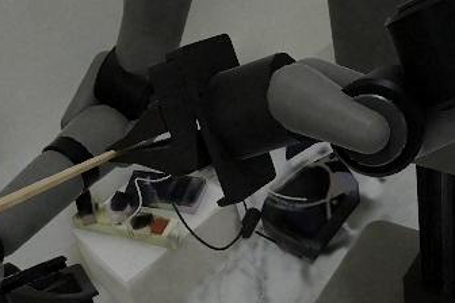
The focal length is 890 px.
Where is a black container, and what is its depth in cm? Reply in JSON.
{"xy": [329, 202], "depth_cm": 185.5}
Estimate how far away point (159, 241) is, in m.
1.721
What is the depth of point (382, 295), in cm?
149.7
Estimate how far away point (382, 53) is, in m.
0.931
